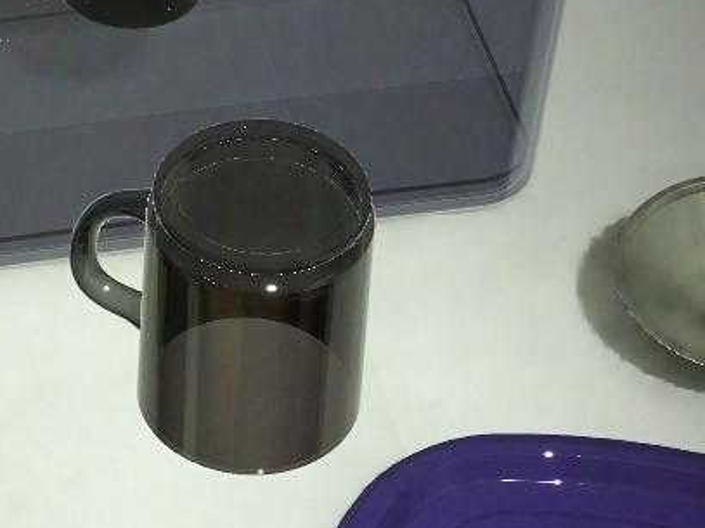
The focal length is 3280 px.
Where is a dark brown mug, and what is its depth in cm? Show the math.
Pixel: (255, 269)
Opposite edges: (178, 143), (332, 451)
Apparent span = √((332 − 178)² + (451 − 143)²) = 344 px
True span ≈ 11.1 cm
Distance from the camera = focal length × true span / apparent span = 3280 × 11.1 / 344 = 105.8 cm
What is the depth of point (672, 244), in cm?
106.5
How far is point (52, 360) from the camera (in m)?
1.06
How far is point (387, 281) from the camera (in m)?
1.09
